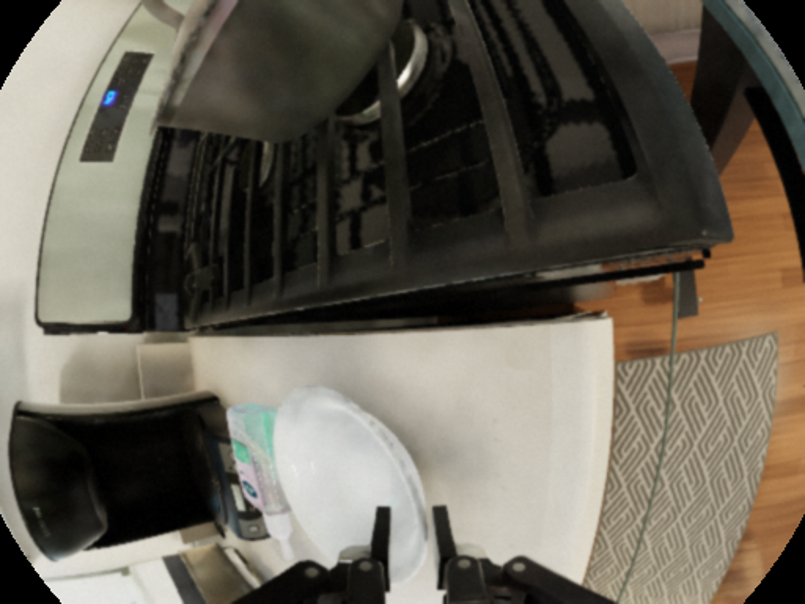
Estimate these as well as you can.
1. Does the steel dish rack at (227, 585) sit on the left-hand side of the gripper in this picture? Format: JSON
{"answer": true}
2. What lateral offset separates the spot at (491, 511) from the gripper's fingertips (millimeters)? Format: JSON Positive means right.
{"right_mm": 42}
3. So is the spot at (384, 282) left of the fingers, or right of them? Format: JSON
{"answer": "left"}
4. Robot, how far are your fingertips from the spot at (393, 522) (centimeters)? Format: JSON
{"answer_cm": 6.0}
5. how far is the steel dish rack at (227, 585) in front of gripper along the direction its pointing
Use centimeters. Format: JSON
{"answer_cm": 16.3}
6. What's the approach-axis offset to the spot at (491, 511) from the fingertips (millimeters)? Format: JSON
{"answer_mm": 9}
